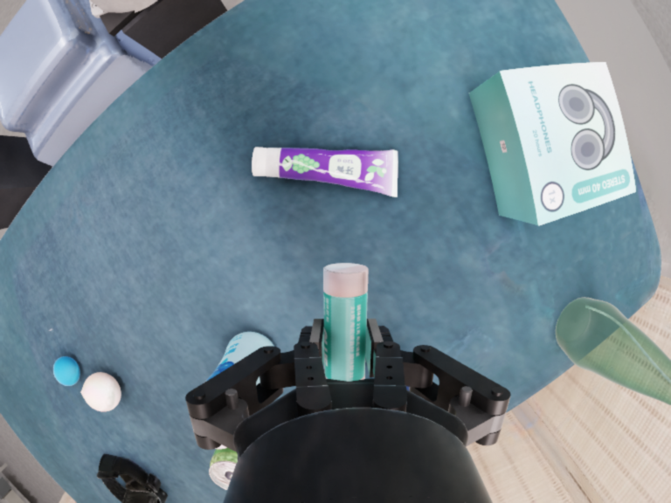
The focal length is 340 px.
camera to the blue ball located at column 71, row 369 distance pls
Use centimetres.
Looks like 41.5 centimetres.
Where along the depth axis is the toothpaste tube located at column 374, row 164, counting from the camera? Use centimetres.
Its depth is about 37.2 centimetres.
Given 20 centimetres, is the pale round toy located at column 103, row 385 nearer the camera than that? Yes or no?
no
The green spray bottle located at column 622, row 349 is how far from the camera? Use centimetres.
28.7 centimetres, roughly.
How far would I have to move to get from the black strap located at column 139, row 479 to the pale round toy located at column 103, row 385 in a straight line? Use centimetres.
Close to 22.0 centimetres.
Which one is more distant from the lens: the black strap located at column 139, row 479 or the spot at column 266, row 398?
I'd go with the black strap located at column 139, row 479.
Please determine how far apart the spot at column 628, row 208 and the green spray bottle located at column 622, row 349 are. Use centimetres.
24.4 centimetres or so.
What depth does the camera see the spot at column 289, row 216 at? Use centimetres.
Somewhere near 40.0 centimetres.
